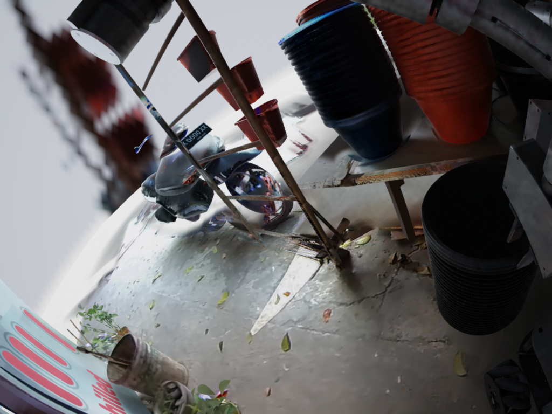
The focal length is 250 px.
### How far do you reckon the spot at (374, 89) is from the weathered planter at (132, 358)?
approximately 164.1 centimetres

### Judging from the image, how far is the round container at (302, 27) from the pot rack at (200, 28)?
approximately 30.5 centimetres

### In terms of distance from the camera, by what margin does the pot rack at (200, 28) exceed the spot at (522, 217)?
approximately 37.5 centimetres

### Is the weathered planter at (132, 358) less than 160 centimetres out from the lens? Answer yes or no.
yes

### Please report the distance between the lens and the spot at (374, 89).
approximately 60.7 centimetres

